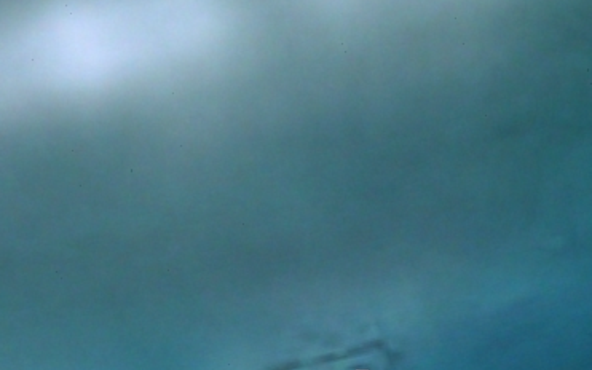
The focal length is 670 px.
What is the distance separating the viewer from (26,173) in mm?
194

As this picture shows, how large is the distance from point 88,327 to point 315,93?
0.106 meters

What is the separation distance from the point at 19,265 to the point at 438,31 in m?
0.139

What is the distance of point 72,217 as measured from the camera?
7.84 inches

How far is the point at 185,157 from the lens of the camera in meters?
0.187

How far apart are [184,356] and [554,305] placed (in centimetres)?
11.8

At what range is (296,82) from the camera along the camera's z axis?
0.174 metres

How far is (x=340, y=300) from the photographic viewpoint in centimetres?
20.2

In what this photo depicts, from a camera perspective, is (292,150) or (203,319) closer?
(292,150)

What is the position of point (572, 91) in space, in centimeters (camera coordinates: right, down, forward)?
(7.1, -2.4, 16.6)

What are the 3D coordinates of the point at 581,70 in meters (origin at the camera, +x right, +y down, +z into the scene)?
(0.072, -0.029, 0.164)

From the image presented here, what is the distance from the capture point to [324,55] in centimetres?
17.0

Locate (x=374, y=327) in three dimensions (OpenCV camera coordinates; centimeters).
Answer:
(2.4, 4.5, 20.5)

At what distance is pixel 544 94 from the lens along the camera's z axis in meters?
0.167

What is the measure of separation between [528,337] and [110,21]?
5.87 inches

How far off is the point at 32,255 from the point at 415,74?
0.406ft

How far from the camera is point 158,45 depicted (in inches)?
6.86

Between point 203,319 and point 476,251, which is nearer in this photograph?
point 476,251

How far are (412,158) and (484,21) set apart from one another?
40 mm

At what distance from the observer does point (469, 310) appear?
0.198 m
